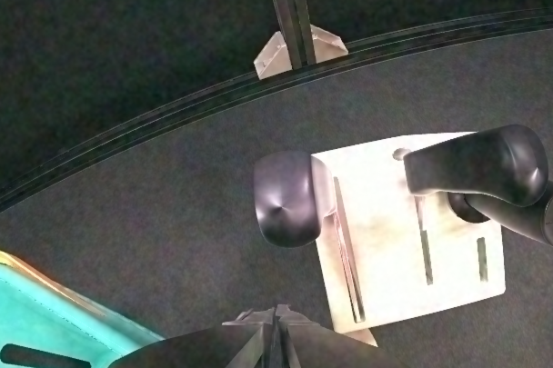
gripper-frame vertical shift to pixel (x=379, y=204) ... Up by 3.6 cm
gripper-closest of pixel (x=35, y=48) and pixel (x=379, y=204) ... Pixel (x=379, y=204)
